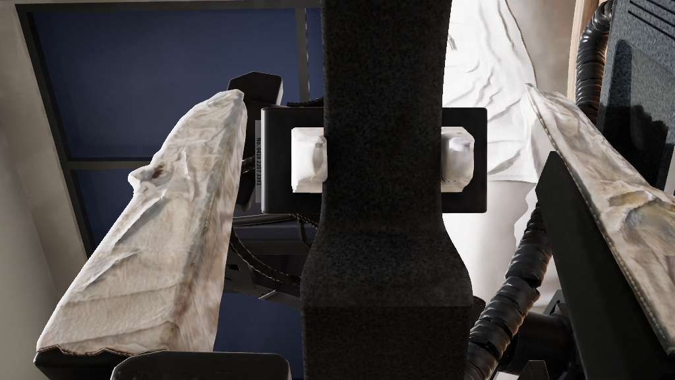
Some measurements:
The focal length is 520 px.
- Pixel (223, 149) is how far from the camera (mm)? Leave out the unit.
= 103
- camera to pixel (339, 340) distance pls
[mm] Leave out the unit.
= 147
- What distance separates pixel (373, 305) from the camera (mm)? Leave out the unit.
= 142
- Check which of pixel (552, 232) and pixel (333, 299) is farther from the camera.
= pixel (333, 299)
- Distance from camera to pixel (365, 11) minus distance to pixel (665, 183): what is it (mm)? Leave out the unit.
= -65
